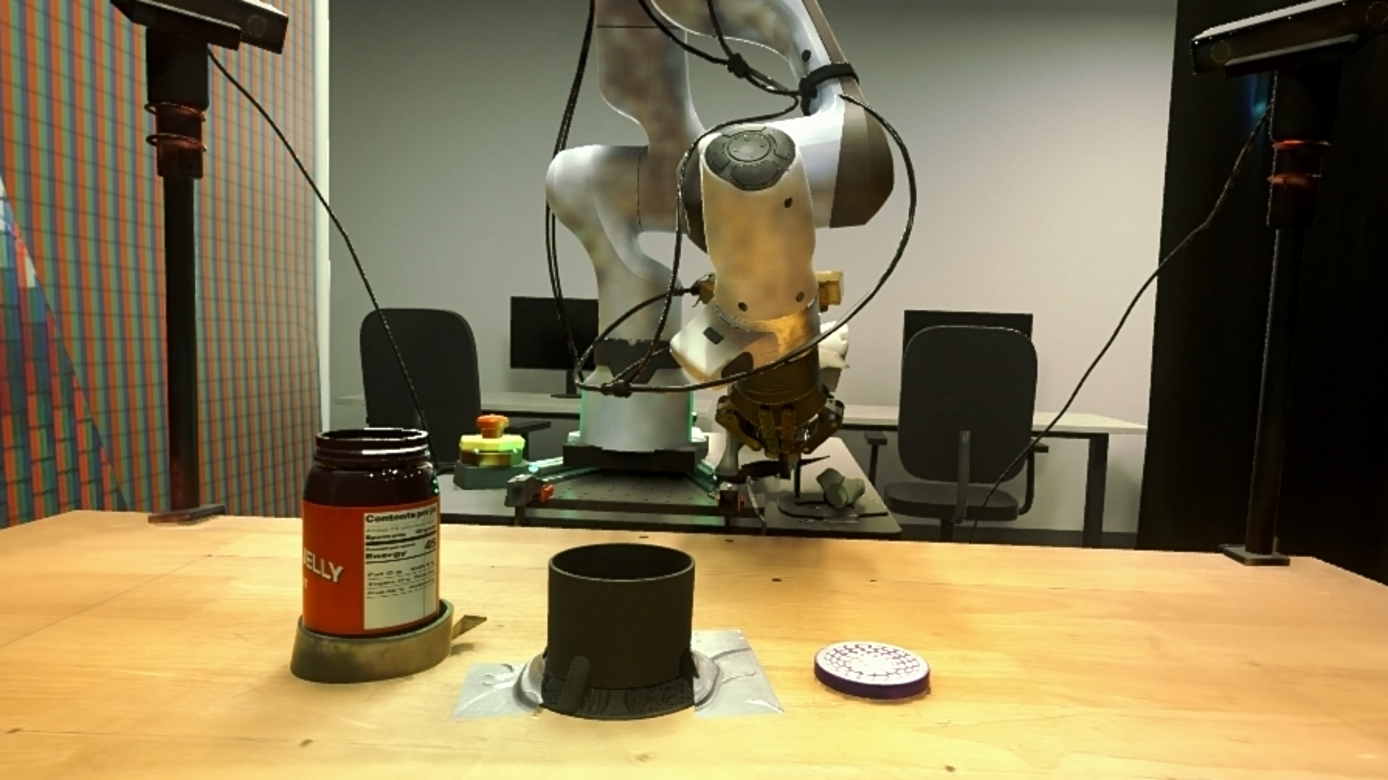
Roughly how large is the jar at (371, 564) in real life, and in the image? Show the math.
Real span ≈ 12.4 cm
Opposite edges: (371, 428), (371, 638)
Span in the image = 638 − 428 = 210 px
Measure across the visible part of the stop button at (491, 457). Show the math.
Real span ≈ 9.6 cm
Opposite edges: (491, 415), (491, 490)
Span in the image = 490 − 415 = 75 px
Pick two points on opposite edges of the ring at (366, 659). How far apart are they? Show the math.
Real span ≈ 9.5 cm
Opposite edges: (291, 653), (466, 632)
Span in the image = √((466 − 291)² + (653 − 632)²) = 176 px
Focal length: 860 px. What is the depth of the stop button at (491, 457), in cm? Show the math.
Depth = focal length × real span ÷ span in the image = 860 × 9.6 ÷ 75 = 110.1 cm
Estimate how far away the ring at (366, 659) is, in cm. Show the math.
Depth = focal length × real span ÷ span in the image = 860 × 9.5 ÷ 176 = 46.4 cm
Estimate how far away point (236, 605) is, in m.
0.58
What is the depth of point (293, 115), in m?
1.73
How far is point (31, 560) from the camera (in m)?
0.66
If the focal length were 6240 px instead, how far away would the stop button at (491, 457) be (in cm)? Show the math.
Depth = focal length × real span ÷ span in the image = 6240 × 9.6 ÷ 75 = 798.7 cm
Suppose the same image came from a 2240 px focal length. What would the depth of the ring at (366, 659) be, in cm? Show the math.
Depth = focal length × real span ÷ span in the image = 2240 × 9.5 ÷ 176 = 120.9 cm
